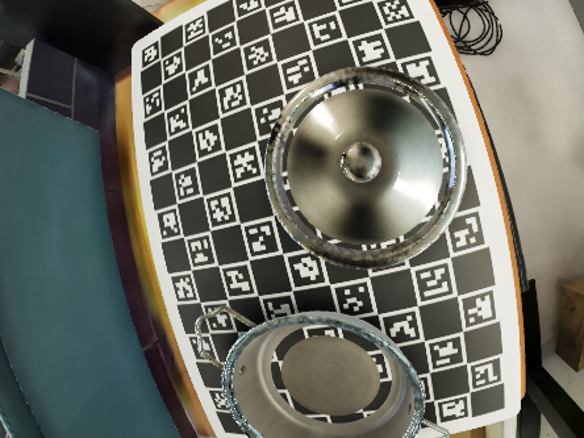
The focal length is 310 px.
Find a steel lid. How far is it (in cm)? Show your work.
Pixel: (383, 157)
Opposite edges: (365, 88), (365, 244)
Size in the image = 244 - 88 = 156 px
Actual size ~ 7.6 cm
Distance from the camera = focal length * actual size / size in the image = 310 * 7.6 / 156 = 15.1 cm
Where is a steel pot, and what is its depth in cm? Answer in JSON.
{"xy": [405, 400], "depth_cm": 13.0}
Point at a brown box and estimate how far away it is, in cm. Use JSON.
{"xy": [583, 337], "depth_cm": 50.4}
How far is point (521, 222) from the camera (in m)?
0.676
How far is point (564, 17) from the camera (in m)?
0.658
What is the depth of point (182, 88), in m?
0.173
